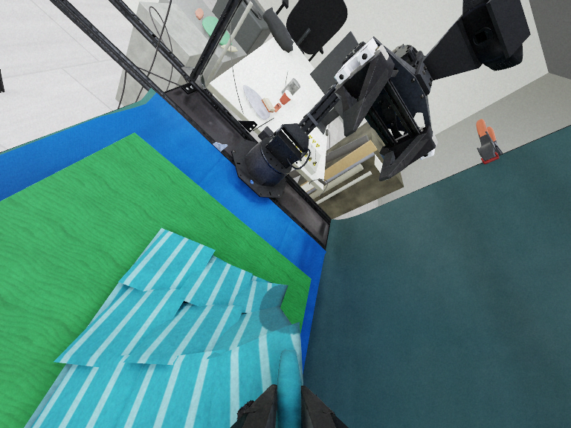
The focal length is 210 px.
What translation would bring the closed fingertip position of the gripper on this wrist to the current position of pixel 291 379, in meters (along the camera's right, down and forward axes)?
(0.001, -0.011, -0.008)

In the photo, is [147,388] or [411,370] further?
[411,370]

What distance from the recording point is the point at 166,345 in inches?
7.73

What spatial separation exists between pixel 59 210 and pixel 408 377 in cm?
61.6

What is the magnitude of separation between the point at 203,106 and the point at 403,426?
0.89 meters

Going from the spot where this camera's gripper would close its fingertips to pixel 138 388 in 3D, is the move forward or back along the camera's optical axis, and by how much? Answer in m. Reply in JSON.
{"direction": "forward", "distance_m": 0.049}

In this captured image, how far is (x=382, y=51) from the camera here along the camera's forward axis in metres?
0.21

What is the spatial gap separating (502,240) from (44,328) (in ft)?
2.42

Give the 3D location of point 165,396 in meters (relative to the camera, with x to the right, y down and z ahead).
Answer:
(-0.093, 0.141, 0.162)

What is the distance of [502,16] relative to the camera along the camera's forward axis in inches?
7.52

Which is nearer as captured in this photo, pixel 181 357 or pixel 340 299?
pixel 181 357

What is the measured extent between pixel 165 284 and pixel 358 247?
0.59 m

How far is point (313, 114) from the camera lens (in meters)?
0.60

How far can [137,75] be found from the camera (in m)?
0.51

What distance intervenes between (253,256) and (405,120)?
35.0cm

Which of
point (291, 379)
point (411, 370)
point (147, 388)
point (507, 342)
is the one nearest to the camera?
point (291, 379)

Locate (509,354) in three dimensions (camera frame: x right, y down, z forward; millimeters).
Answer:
(349, 219, 326)

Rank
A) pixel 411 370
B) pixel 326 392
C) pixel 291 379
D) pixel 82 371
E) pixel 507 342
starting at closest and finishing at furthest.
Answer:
1. pixel 291 379
2. pixel 82 371
3. pixel 507 342
4. pixel 411 370
5. pixel 326 392

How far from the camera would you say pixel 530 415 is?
0.917ft

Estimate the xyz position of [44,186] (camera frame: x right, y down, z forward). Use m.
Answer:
(-0.302, -0.034, 0.262)

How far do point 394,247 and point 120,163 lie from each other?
2.191 feet

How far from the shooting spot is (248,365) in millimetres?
156

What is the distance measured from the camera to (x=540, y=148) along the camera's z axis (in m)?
0.51

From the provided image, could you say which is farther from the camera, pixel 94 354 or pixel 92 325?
pixel 92 325

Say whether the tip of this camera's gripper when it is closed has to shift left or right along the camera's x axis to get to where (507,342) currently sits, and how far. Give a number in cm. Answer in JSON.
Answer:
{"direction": "right", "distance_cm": 35.5}

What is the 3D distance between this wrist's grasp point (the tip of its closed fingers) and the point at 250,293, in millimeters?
190

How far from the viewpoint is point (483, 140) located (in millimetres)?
637
